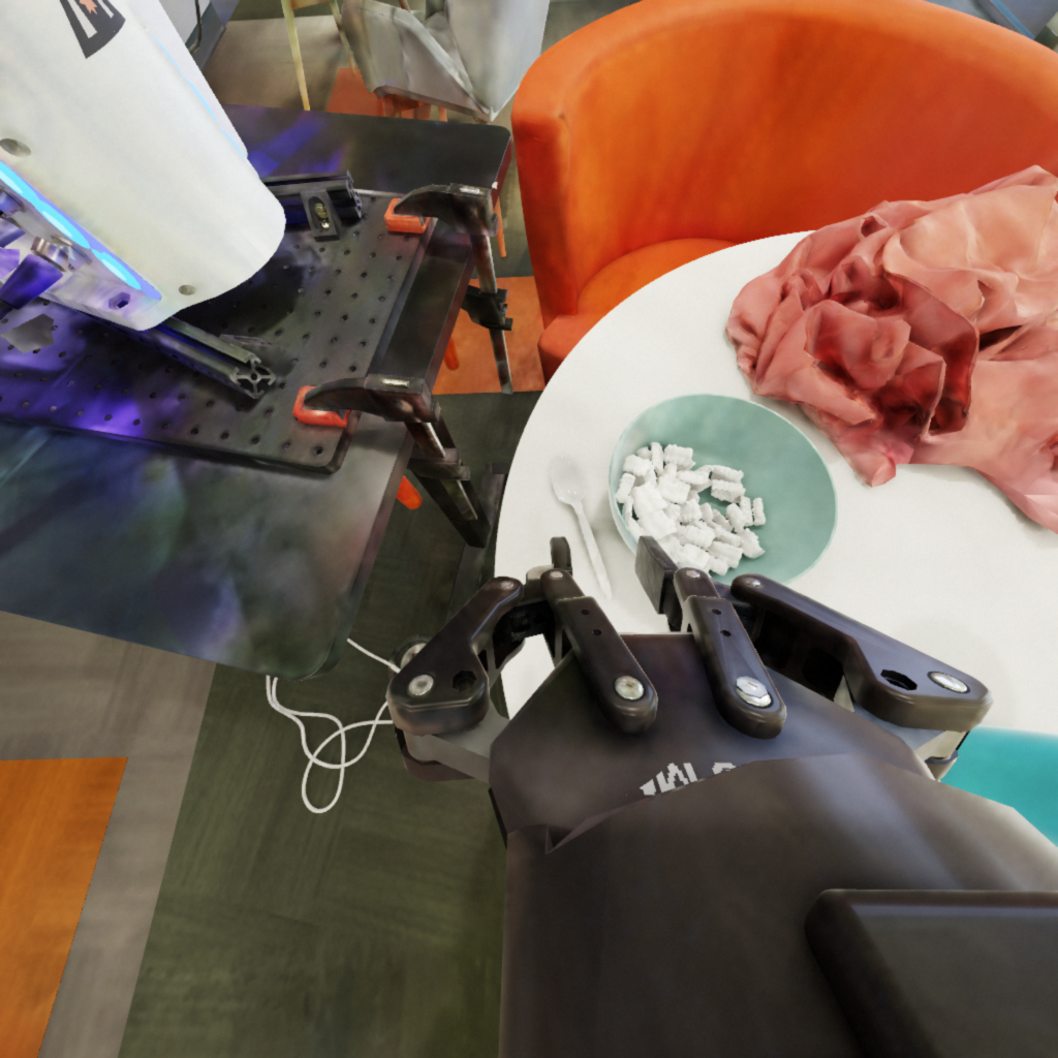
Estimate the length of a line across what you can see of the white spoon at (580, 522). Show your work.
Physical size ≈ 14.1 cm
Opposite edges: (558, 456), (604, 594)
Size in pixels = √((604 - 558)² + (594 - 456)²) = 145 px
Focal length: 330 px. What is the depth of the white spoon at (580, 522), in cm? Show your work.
Depth = focal length × physical size / size in pixels = 330 × 14.1 / 145 = 32.1 cm
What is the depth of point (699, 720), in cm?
6.9
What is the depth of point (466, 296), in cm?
36.9
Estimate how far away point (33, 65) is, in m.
0.16
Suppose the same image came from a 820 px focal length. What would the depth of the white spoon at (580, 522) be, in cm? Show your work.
Depth = focal length × physical size / size in pixels = 820 × 14.1 / 145 = 79.7 cm
